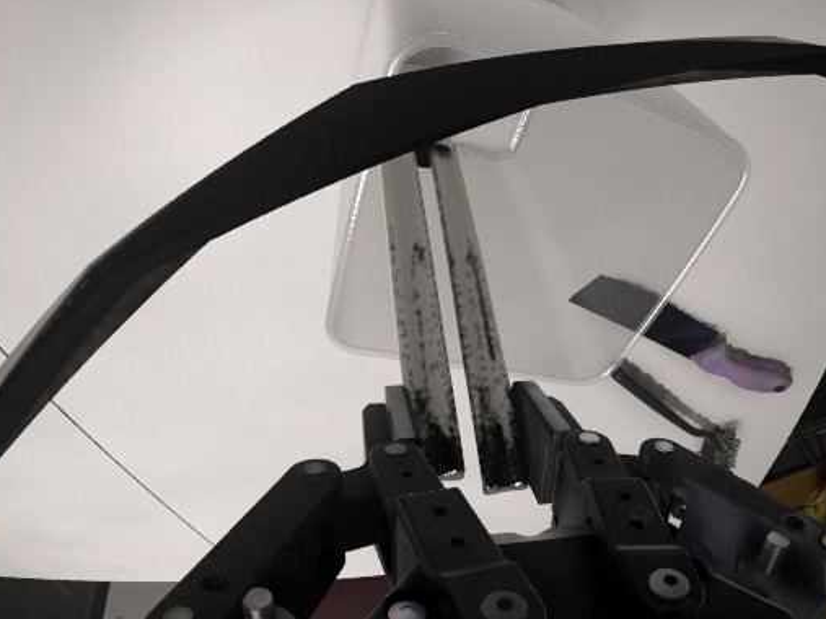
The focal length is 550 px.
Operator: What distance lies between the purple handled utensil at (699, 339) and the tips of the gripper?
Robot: Around 0.337 metres
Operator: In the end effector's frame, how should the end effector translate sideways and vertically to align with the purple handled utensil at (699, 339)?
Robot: 0.253 metres to the right, 0.040 metres down
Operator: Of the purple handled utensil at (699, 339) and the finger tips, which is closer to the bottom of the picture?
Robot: The finger tips
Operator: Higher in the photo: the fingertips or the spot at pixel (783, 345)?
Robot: The spot at pixel (783, 345)
